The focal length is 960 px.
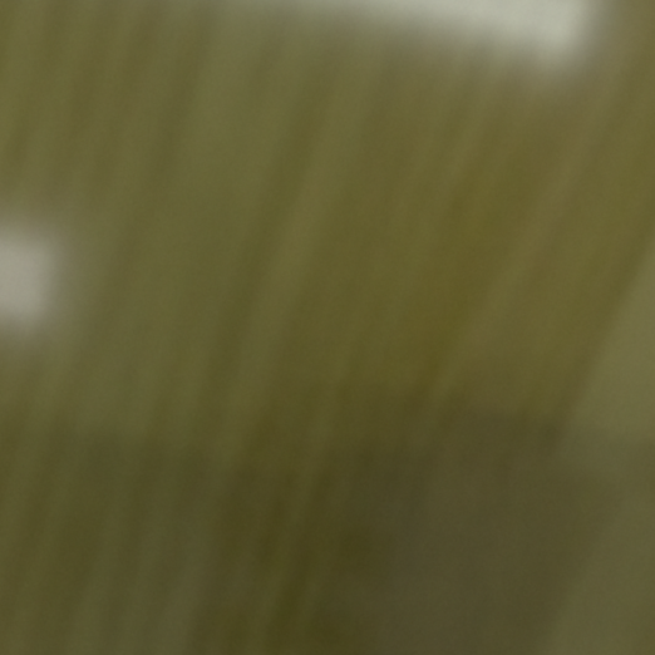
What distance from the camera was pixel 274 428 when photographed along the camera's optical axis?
0.126m

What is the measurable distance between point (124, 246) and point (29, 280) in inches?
0.51

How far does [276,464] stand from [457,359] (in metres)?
0.028

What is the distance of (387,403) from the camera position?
125 millimetres

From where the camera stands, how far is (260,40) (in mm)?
110

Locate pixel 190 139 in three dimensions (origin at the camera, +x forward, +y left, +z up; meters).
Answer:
(0.114, 0.016, 0.022)

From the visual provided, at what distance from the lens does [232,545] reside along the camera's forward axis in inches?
5.21

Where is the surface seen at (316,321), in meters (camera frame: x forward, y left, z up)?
(0.121, 0.001, 0.001)

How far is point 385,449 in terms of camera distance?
127 mm

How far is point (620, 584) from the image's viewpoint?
134 millimetres

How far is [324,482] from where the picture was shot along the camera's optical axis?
129mm

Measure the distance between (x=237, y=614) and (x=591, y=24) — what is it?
90 mm

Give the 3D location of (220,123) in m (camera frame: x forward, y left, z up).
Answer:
(0.113, 0.013, 0.024)

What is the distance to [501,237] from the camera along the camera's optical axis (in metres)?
0.118

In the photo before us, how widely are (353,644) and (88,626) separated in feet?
0.125

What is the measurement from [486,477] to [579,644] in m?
0.031

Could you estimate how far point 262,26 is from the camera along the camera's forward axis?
11.0cm

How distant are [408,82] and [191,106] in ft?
0.083
